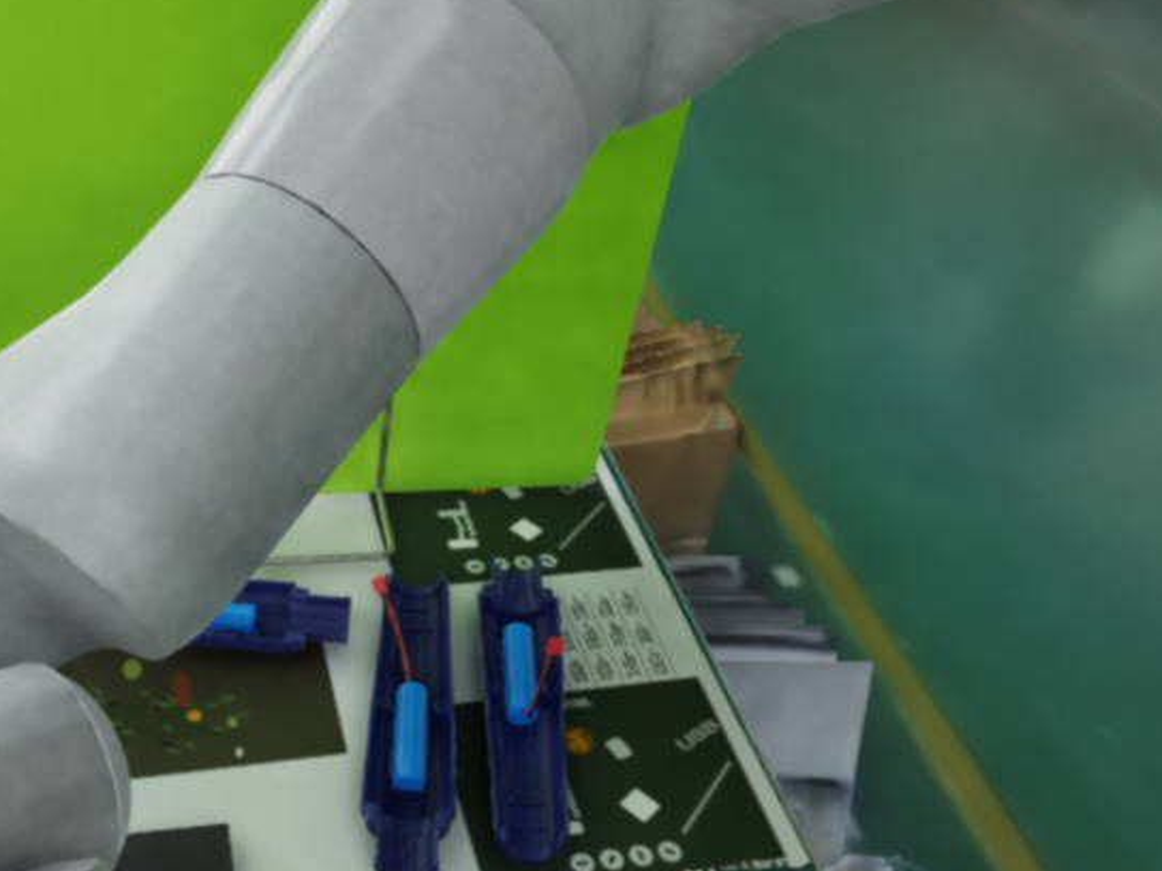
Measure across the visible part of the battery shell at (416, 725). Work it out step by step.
Actual span ≈ 3.8 cm
Opposite edges: (368, 725), (455, 725)
Span in the image = 455 − 368 = 87 px
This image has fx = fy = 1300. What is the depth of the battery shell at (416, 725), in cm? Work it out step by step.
Depth = focal length × actual span / span in the image = 1300 × 3.8 / 87 = 56.8 cm
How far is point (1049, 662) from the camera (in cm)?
174.0
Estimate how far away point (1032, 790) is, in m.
1.573
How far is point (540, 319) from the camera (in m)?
0.627
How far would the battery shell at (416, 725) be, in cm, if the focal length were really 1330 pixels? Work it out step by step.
Depth = focal length × actual span / span in the image = 1330 × 3.8 / 87 = 58.1 cm
